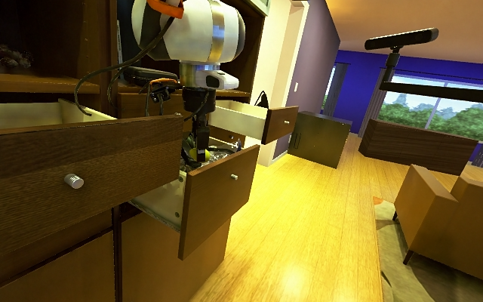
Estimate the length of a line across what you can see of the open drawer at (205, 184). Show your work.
True size ≈ 30.9 cm
Edge pixels: (163, 223), (247, 147)
Size in pixels = √((247 - 163)² + (223 - 147)²) = 113 px
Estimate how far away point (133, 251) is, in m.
0.669
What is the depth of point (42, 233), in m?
0.233
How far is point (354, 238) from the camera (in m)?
1.896
